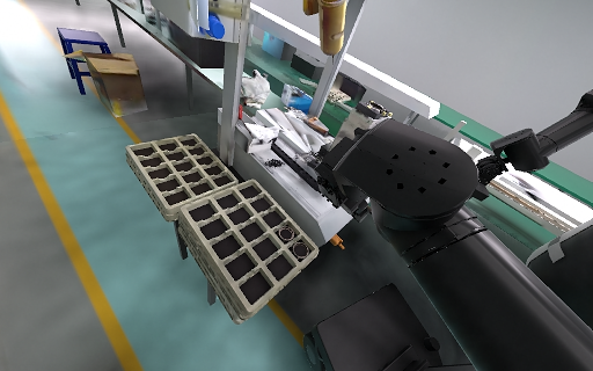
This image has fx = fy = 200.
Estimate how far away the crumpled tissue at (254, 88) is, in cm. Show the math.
Physical span ≈ 14.1 cm
Opposite edges: (245, 97), (265, 79)
Span in the image = sqrt((265 - 245)^2 + (97 - 79)^2) = 27 px
Distance = focal length * physical span / span in the image = 200 * 14.1 / 27 = 104.4 cm
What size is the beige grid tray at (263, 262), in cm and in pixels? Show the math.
Physical span ≈ 30.3 cm
Opposite edges: (198, 199), (280, 289)
Span in the image = sqrt((280 - 198)^2 + (289 - 199)^2) = 122 px
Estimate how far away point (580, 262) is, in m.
0.37
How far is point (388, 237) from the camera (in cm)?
20.2
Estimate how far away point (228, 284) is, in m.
0.40
